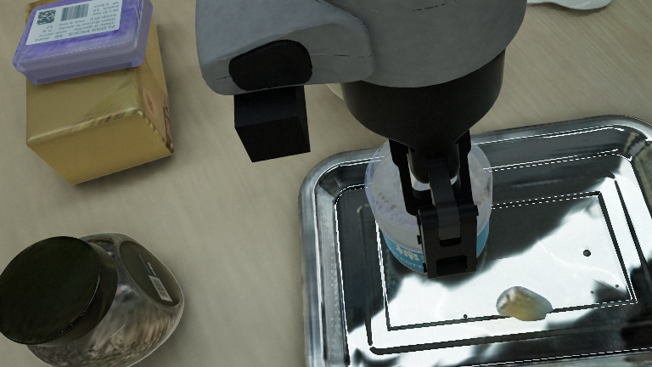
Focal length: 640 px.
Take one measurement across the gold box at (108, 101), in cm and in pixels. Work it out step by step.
True size ≈ 11.9 cm
Endpoints: (26, 127), (165, 84)
Apparent size = √((165 - 26)² + (127 - 84)²) = 145 px
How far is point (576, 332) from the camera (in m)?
0.404
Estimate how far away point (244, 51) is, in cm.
23.3
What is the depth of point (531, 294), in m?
0.421
